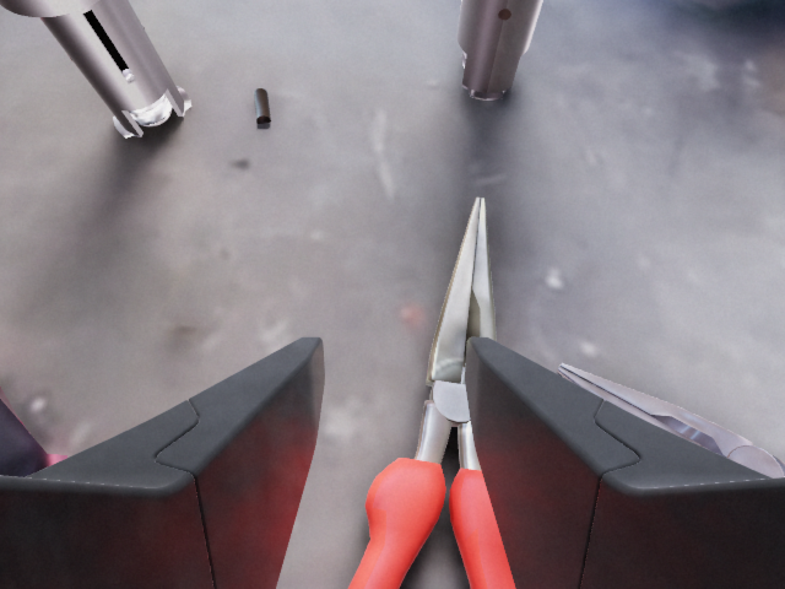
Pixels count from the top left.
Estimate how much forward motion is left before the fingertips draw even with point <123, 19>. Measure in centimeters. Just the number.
8.3

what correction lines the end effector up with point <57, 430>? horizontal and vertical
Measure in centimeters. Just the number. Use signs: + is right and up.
(-10.2, -4.2)

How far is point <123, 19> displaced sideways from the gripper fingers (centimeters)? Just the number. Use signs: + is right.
-8.5

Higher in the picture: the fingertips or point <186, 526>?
the fingertips

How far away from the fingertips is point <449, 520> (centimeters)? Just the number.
6.6

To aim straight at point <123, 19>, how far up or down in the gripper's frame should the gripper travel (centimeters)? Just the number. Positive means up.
7.6

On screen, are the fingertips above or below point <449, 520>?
above

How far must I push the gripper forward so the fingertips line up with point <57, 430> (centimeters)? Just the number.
3.5

